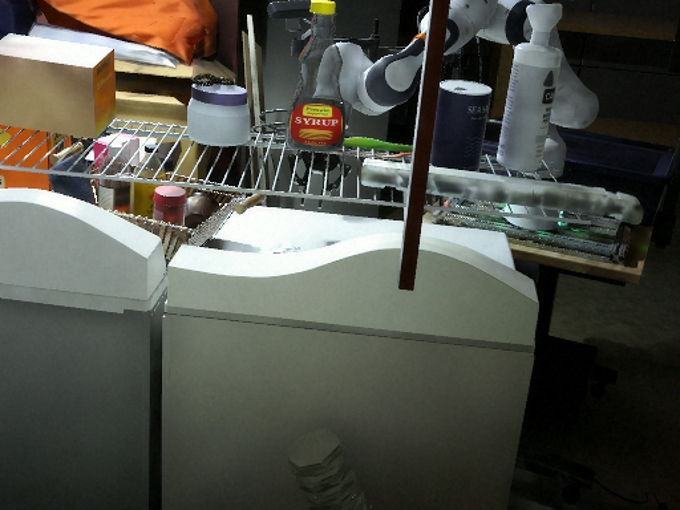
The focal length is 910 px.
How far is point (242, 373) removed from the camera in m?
1.691

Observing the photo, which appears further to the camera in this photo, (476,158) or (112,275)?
(112,275)

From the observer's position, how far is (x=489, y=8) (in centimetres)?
200.4

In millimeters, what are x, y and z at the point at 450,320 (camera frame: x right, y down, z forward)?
(198, 117, 1613)

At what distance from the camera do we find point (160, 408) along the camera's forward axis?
183.6 centimetres

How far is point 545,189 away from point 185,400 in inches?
31.42

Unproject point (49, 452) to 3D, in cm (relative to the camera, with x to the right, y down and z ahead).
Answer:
(-58.1, 39.5, 181.4)

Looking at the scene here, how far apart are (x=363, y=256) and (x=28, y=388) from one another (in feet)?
2.351

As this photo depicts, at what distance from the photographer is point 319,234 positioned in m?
2.012

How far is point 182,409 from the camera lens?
5.679ft

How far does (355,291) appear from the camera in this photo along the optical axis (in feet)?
5.271

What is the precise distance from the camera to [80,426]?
70.20 inches

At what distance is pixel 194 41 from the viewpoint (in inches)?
139.65

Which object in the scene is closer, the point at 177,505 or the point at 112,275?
the point at 112,275

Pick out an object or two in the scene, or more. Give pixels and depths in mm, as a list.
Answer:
- orange box (64, 101): 1452 mm
- white jar (219, 118): 1478 mm
- white spray bottle (514, 148): 1516 mm

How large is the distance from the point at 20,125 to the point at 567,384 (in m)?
1.943

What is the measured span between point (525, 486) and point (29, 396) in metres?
1.564

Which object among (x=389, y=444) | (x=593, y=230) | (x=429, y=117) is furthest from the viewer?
(x=593, y=230)
